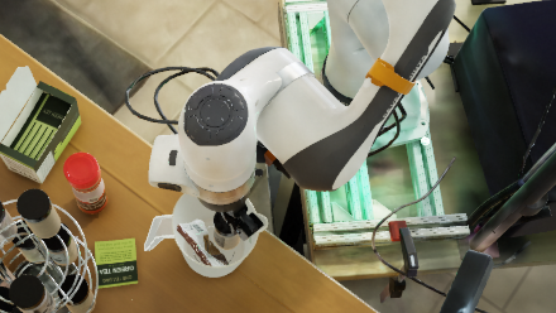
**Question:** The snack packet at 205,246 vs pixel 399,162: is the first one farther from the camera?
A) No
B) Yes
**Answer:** A

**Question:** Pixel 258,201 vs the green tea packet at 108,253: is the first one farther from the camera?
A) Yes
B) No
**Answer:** A

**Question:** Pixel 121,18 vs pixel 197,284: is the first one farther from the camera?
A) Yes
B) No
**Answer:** A

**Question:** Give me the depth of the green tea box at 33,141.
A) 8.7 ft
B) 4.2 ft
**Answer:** B

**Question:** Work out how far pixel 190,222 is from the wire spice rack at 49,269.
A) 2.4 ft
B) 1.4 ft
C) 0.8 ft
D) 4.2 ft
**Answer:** C

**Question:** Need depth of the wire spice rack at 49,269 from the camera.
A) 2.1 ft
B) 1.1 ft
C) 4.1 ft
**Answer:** C

